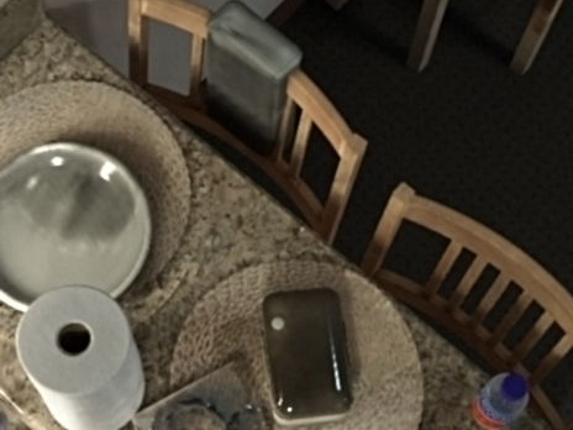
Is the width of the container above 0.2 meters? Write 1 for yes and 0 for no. 0
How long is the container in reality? 0.19 meters
